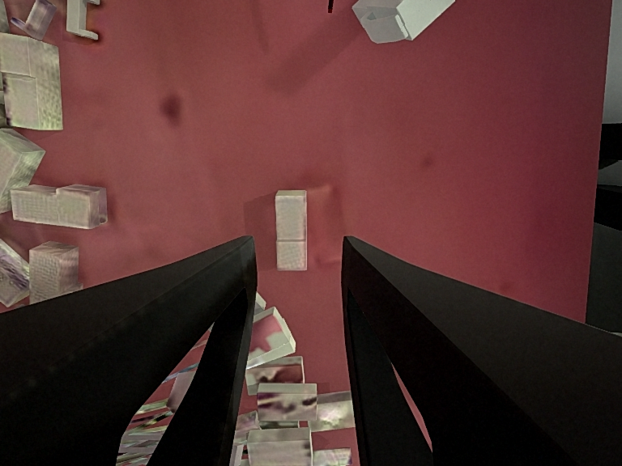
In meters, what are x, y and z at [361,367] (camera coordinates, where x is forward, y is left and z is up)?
(0.068, -0.010, -0.027)

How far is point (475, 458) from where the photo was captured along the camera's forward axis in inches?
0.90

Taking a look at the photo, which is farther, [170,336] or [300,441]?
[300,441]

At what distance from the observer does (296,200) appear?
106 mm

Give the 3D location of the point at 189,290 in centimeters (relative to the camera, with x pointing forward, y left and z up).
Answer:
(4.5, 1.6, -0.7)

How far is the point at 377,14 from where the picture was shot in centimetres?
8.6

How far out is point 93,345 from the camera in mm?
27

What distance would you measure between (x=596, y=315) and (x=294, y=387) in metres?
0.769

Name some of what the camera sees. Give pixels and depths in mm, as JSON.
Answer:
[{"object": "small white clip", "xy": [78, 6], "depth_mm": 97}, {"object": "cream connector", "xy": [294, 255], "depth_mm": 109}]

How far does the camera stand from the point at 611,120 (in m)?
0.550

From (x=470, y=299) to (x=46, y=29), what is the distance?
5.24 inches

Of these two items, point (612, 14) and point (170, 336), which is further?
point (612, 14)

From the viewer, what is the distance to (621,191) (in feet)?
1.644

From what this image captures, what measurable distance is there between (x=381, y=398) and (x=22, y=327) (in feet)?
0.186

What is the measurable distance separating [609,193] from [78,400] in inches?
25.93

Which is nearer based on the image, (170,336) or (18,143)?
(170,336)

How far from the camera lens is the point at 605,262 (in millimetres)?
620

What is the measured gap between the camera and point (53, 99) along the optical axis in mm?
104
